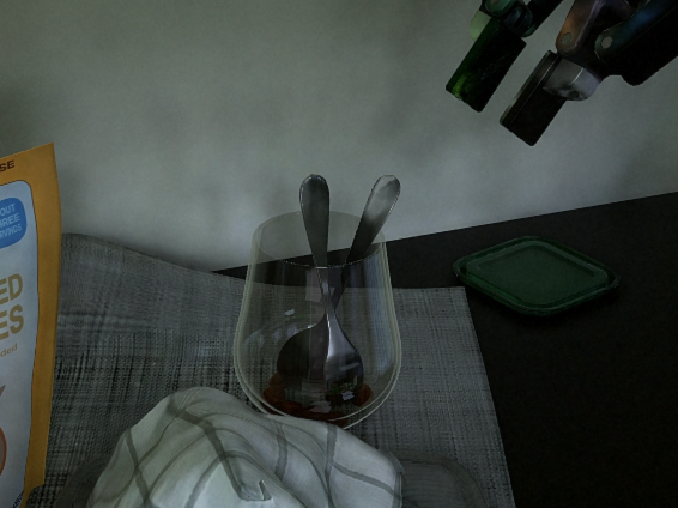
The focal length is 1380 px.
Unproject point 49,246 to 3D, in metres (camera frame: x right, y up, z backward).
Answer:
(-0.133, 0.004, -0.636)

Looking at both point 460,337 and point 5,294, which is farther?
point 460,337

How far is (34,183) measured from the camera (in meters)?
0.62

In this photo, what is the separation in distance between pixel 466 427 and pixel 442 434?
1.6 cm

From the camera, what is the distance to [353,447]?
2.246 feet

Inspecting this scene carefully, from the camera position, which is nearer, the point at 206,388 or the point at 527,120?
the point at 527,120

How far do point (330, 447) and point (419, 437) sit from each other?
9.4 cm

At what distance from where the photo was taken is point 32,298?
2.094 feet

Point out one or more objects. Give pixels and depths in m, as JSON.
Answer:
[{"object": "spoon", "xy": [381, 194], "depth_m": 0.680}, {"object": "silver fork", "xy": [314, 195], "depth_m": 0.667}, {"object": "green lid", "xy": [562, 277], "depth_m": 0.927}]

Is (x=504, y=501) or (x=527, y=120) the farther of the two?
(x=504, y=501)

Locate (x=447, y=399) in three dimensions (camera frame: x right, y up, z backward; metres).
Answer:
(0.062, -0.083, -0.793)

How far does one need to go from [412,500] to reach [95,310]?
0.865ft

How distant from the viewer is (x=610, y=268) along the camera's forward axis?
3.074 ft

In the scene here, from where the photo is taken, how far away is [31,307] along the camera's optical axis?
25.17 inches

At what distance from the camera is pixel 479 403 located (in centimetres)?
78.9

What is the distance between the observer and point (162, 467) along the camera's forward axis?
1.941 ft

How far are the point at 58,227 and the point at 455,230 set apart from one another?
424 mm

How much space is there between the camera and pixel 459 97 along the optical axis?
1.973ft
